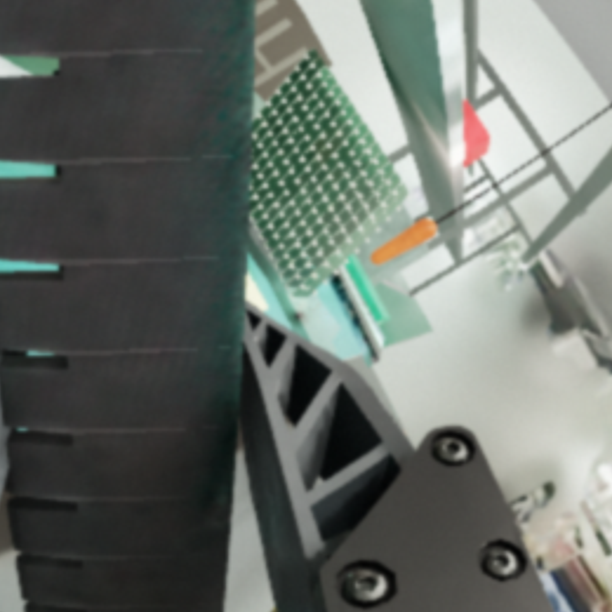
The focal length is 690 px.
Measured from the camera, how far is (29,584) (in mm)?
121

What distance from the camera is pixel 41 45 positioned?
0.08 m

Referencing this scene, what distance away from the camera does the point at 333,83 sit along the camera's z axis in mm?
1138

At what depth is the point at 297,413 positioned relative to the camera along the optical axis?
0.398 ft

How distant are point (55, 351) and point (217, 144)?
4.0cm

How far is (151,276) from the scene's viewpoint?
3.88 inches

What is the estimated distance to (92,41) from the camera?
8.3 centimetres

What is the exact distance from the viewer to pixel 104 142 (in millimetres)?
89

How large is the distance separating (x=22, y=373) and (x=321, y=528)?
5.1cm

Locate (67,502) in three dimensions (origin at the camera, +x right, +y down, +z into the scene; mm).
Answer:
(-41, 37, 116)

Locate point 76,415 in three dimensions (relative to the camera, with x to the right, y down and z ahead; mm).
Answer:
(-36, 19, 106)

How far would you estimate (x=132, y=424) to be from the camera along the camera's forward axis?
109 millimetres

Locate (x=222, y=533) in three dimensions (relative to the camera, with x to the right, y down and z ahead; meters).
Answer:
(-0.014, 0.042, 0.123)

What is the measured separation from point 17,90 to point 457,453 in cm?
7.5

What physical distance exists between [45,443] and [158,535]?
0.03 metres

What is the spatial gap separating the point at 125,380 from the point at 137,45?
0.168 feet

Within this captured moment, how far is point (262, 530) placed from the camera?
0.10 metres
